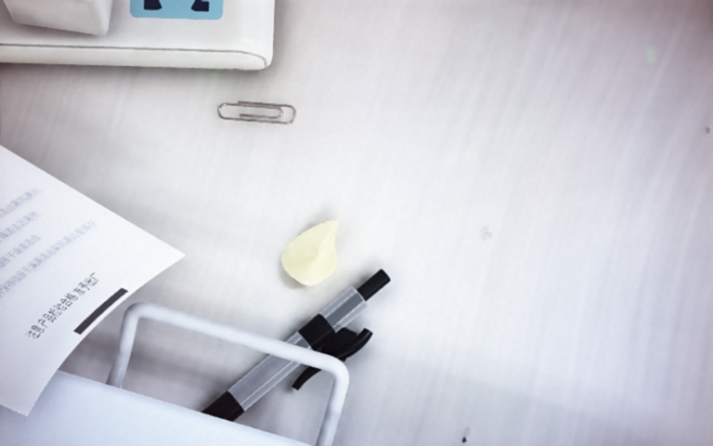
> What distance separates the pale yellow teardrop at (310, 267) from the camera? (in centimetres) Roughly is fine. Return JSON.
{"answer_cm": 81}
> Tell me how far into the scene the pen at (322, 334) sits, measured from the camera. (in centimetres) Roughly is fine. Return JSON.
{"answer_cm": 80}
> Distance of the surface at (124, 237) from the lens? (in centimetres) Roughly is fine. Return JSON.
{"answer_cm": 77}
